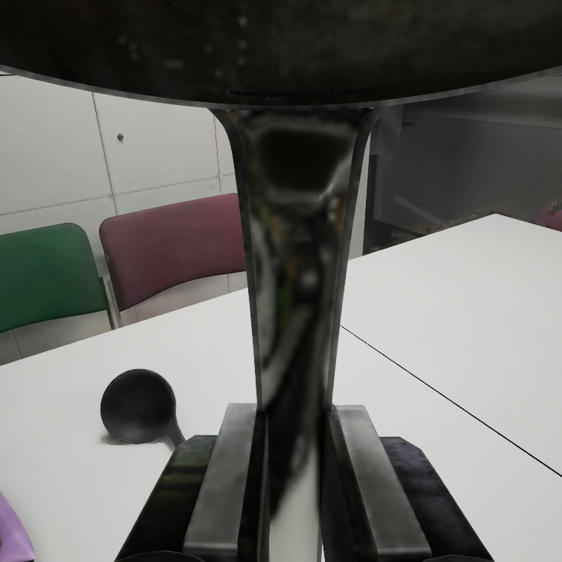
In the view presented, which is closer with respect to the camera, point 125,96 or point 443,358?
point 125,96

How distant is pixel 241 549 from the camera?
0.04 m

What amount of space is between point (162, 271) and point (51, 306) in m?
0.32

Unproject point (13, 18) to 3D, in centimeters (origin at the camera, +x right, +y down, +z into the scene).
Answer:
(-2.7, -2.7, 4.5)

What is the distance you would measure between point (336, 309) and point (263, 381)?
0.051 ft

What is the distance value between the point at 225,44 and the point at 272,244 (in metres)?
0.03

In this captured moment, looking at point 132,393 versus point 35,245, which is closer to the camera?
point 132,393

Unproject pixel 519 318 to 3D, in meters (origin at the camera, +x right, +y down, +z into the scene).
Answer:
(0.419, 0.066, 0.767)

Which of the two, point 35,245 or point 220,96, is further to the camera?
point 35,245

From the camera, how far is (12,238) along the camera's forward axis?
1.12 metres

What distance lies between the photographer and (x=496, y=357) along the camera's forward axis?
67.1 cm

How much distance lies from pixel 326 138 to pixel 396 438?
45 millimetres

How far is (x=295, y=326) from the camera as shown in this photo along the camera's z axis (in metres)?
0.06

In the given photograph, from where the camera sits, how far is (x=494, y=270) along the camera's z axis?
0.94 metres

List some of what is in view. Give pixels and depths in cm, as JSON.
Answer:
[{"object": "green chair", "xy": [64, 279], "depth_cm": 120.3}, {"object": "plum chair", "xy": [159, 259], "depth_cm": 130.9}, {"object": "black serving spoon", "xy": [132, 417], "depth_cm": 55.9}]

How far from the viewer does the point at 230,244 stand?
1.42 meters

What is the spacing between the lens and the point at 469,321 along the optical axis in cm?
76.2

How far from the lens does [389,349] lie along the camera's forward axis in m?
0.69
